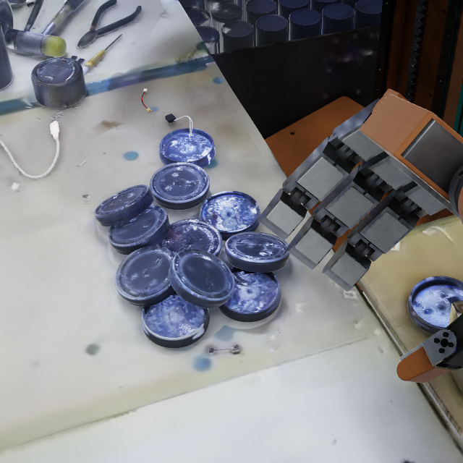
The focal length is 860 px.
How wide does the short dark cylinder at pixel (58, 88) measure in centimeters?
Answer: 6.3
